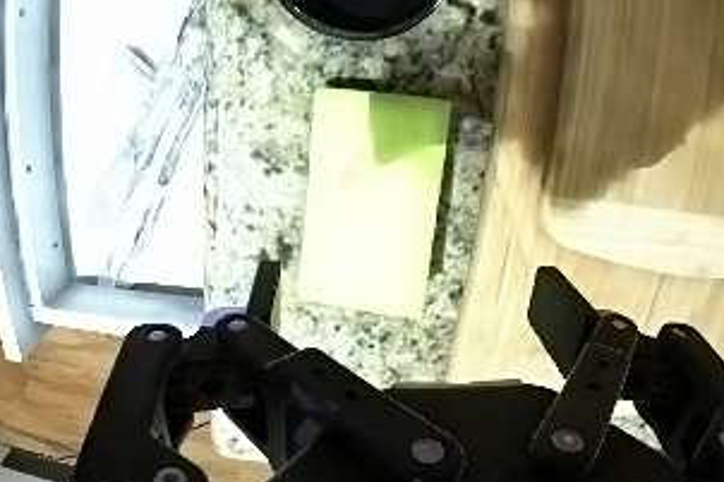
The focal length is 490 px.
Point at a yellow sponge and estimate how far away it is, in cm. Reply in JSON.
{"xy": [351, 243], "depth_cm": 25.2}
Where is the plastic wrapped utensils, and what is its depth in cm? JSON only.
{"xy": [161, 140], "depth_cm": 37.4}
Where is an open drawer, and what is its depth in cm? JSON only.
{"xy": [41, 37], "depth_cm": 35.1}
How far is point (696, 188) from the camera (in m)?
0.224
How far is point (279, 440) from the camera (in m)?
0.098
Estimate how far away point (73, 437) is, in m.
1.508
